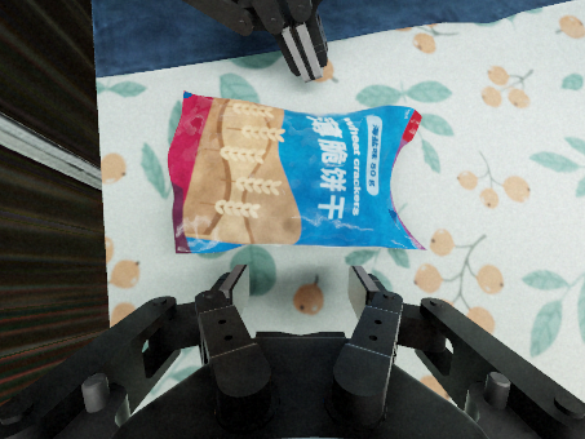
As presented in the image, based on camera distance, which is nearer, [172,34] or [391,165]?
[391,165]

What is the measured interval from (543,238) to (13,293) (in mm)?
747

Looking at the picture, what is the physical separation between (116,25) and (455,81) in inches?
11.70

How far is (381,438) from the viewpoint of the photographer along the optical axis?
0.049 metres

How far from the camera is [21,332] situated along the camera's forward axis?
0.483 meters

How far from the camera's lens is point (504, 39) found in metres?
0.217

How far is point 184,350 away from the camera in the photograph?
0.163 metres

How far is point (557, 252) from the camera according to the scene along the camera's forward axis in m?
0.174

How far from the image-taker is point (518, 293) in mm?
169

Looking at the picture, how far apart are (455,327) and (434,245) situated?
0.353 ft

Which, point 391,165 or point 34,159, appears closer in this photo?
point 391,165

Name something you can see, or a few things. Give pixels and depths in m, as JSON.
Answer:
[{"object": "snack bag", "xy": [322, 159], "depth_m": 0.154}]

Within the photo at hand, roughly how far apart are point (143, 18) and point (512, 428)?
34.1 cm

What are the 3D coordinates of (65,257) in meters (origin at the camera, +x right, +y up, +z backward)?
(-0.476, -0.081, -0.545)

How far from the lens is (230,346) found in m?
0.069

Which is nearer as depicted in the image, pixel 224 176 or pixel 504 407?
pixel 504 407

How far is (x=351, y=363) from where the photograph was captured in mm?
58

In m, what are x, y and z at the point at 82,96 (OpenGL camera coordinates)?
(-0.374, 0.221, -0.471)
